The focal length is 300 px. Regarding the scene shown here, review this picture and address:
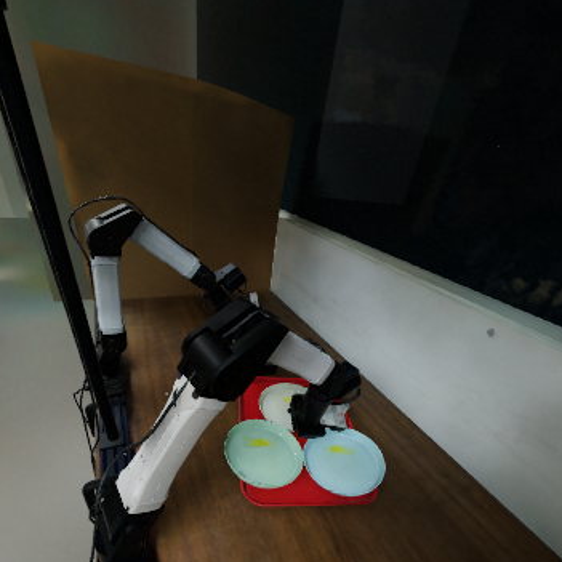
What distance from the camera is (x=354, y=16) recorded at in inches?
45.82

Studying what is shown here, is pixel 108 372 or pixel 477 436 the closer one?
pixel 477 436

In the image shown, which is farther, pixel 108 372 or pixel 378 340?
pixel 378 340

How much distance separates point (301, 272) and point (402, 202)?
0.511 metres

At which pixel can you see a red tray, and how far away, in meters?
(314,495), 0.537 meters

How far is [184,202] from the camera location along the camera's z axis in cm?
130.4

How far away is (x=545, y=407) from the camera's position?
56.0cm

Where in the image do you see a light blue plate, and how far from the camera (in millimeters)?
(337, 461), 616 millimeters

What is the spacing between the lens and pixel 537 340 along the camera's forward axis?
592 millimetres

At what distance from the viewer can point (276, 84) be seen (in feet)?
5.302

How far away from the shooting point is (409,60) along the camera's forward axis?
0.969 meters

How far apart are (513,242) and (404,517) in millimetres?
615

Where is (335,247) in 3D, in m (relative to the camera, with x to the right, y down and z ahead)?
(0.181, -0.061, 1.148)

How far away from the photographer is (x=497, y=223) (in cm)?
72.4

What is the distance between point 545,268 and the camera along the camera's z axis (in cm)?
63.5

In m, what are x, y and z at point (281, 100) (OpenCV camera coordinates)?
(-0.020, -0.696, 1.578)

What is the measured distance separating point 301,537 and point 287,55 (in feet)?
5.579

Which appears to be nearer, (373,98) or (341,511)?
(341,511)

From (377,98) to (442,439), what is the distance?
0.982 m

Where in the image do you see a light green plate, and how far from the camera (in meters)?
(261, 453), 0.604 meters
